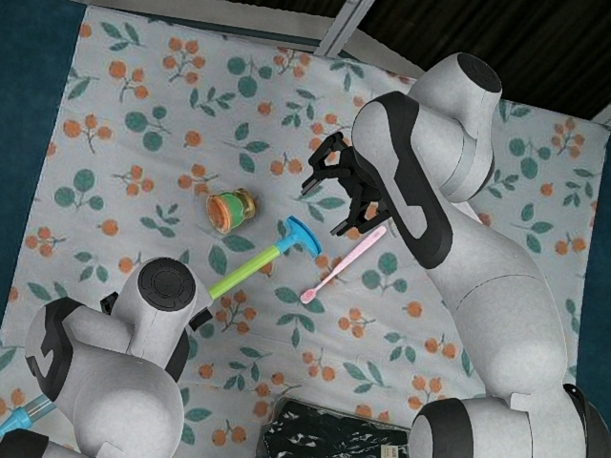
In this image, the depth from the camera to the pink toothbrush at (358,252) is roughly 2.18 m.
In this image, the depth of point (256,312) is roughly 2.11 m.
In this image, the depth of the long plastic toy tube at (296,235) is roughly 2.07 m.
